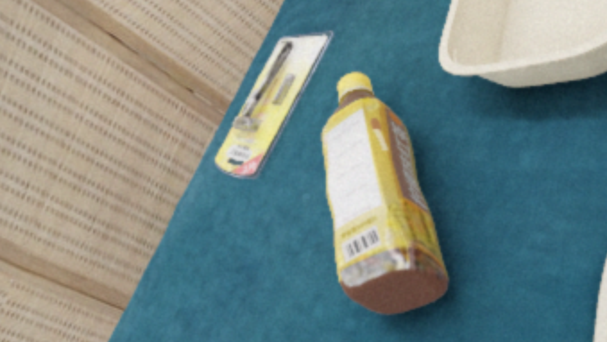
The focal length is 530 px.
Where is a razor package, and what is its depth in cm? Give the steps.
Location: (278, 79)
Edge pixels: (232, 175), (307, 34)
Span in pixels = sqrt((307 - 232)**2 + (175 - 34)**2) = 160 px
Actual span ~ 19.7 cm
Depth = focal length * actual span / span in pixels = 530 * 19.7 / 160 = 65.3 cm
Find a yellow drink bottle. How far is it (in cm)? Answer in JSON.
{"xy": [384, 205], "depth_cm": 35.5}
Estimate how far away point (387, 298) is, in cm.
35.0
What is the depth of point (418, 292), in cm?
34.4
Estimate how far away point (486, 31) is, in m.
0.419
